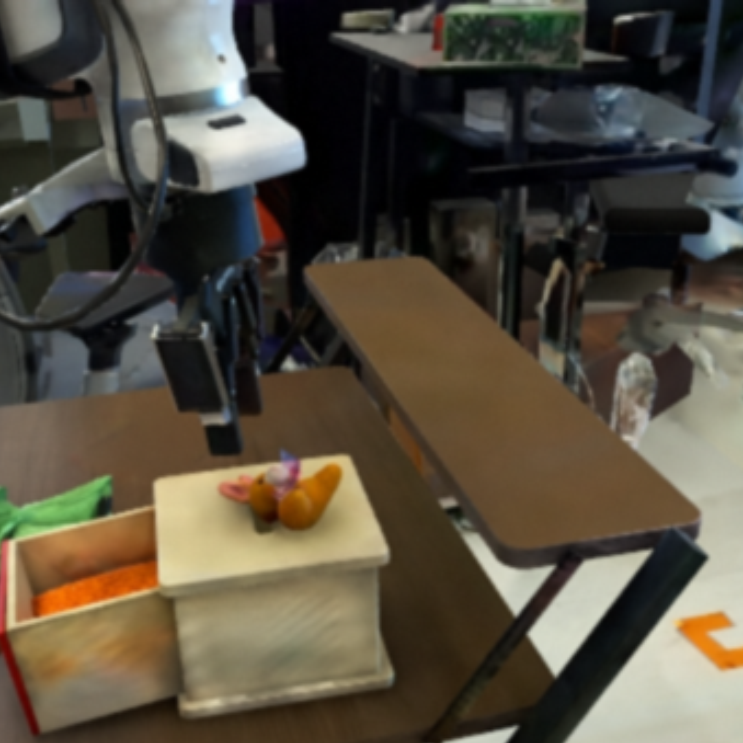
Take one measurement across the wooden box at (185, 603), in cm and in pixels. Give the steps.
Physical size ≈ 17.8 cm
Opposite edges: (168, 477), (201, 716)
Size in the image = √((201 - 168)² + (716 - 477)²) = 241 px
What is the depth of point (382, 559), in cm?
69.6
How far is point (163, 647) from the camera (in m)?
0.71
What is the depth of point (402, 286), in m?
1.14
